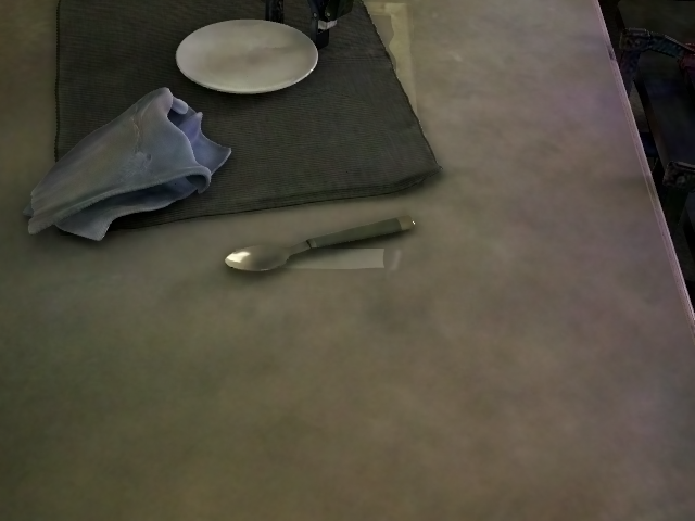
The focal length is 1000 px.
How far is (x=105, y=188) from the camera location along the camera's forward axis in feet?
2.645

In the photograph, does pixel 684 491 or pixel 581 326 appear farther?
pixel 581 326

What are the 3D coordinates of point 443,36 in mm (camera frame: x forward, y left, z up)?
(1074, -103, 241)

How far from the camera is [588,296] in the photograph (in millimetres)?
783

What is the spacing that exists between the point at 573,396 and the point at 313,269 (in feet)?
0.736

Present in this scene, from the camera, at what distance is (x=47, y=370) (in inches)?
27.74

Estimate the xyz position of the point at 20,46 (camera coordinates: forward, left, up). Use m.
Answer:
(1.025, 0.335, 0.220)

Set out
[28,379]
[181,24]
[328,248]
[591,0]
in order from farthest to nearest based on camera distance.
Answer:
[591,0] > [181,24] > [328,248] > [28,379]

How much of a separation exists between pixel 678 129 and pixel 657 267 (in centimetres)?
25.1

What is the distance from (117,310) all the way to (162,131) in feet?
0.572

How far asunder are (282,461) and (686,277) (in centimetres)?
146.0

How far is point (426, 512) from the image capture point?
0.630 metres

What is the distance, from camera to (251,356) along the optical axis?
28.43 inches

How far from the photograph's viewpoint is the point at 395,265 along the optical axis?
2.627ft

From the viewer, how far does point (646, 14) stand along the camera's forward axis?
118.2 cm

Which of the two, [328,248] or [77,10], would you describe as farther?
[77,10]

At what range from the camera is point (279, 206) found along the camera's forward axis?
0.846 meters
